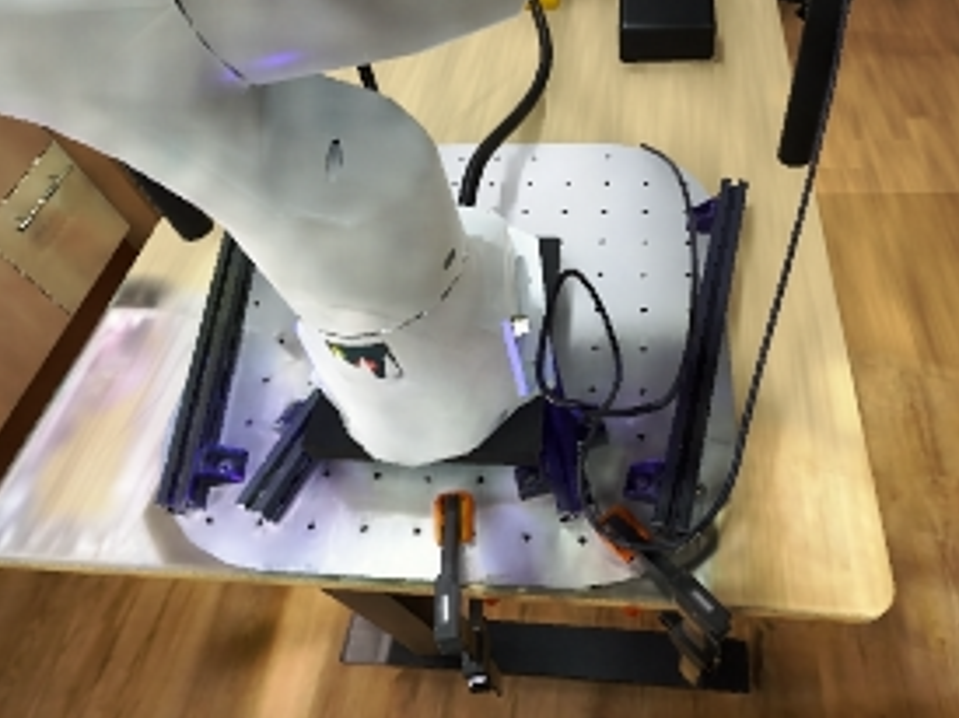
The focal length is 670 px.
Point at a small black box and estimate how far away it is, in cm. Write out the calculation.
Pixel: (684, 29)
Endpoints: (620, 17), (717, 17)
Apparent size = 717 - 620 = 97 px
Physical size ≈ 11.3 cm
Depth = focal length × physical size / apparent size = 670 × 11.3 / 97 = 78.1 cm
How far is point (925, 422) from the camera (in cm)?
136.6
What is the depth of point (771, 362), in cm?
55.1
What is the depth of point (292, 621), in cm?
123.3
